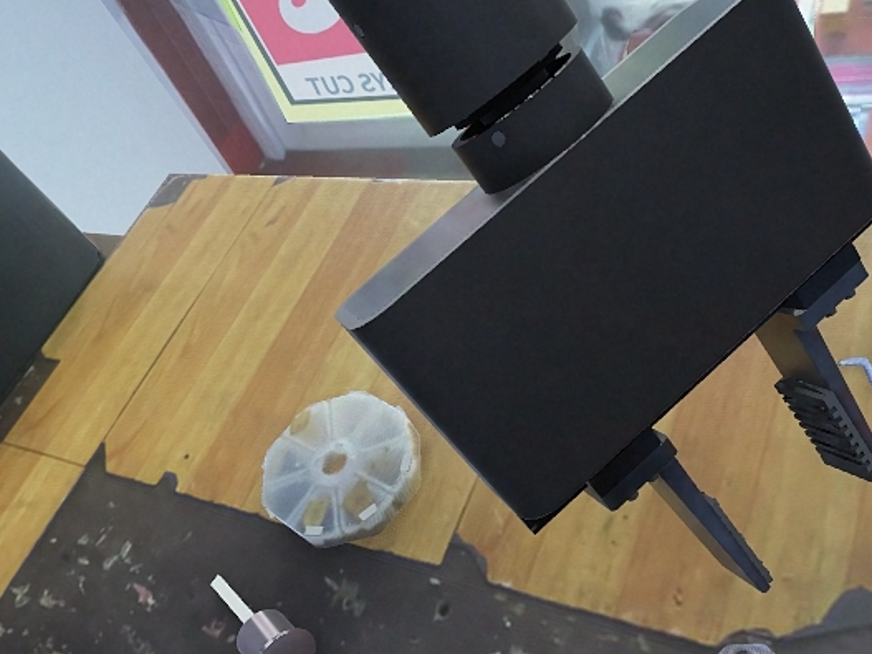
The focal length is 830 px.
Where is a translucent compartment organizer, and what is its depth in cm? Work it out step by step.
Pixel: (333, 480)
Opposite edges: (291, 529), (398, 405)
Size in pixels = √((398 - 291)² + (529 - 405)²) = 164 px
Actual size ≈ 9.8 cm
Depth = focal length · actual size / size in pixels = 830 · 9.8 / 164 = 49.6 cm
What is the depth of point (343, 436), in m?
0.52
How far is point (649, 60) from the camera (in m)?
0.22
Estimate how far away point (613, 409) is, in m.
0.22
